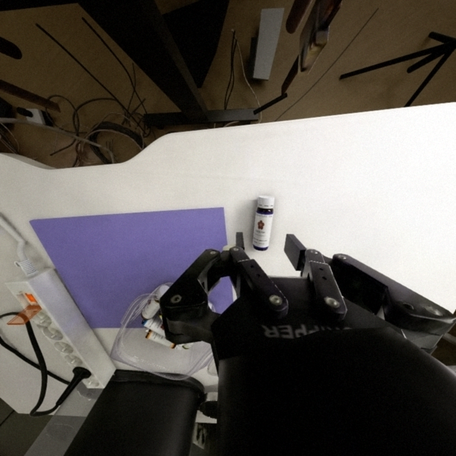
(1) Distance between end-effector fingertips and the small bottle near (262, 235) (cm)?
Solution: 4.6 cm
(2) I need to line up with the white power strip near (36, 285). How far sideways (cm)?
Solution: left 37.4 cm
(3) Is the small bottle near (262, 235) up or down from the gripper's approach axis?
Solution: down
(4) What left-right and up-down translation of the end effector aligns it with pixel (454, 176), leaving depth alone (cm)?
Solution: right 25.1 cm, then up 6.6 cm
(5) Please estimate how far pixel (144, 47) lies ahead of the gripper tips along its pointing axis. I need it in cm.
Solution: 23.2 cm
